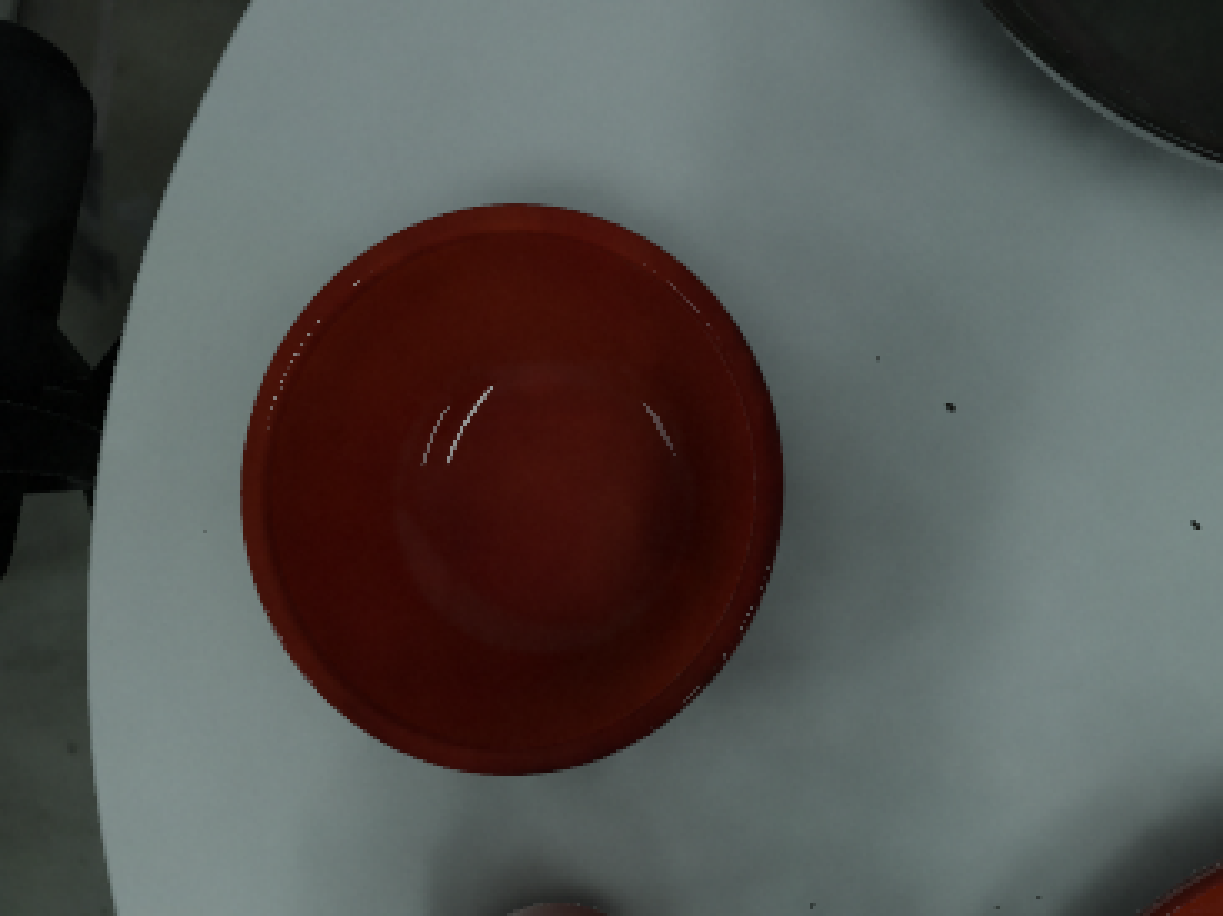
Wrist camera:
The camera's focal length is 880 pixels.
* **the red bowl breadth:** 16.4 centimetres
